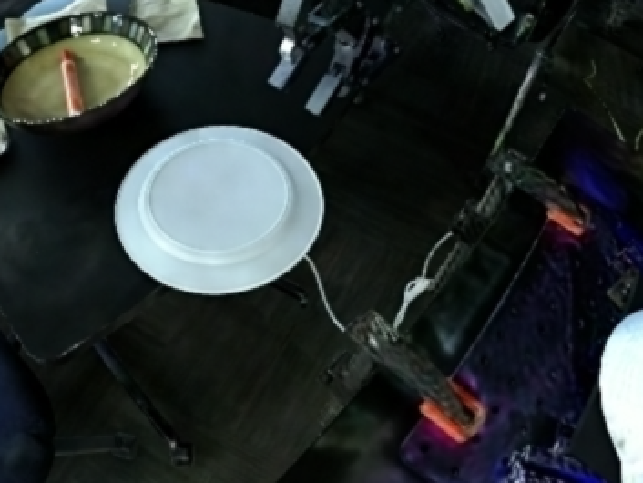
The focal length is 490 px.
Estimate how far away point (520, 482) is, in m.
0.23
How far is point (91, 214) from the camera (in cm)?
42.7
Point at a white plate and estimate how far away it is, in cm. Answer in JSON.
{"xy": [252, 219], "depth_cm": 41.6}
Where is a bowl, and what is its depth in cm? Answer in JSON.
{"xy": [99, 55], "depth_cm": 54.3}
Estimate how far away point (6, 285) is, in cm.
37.6
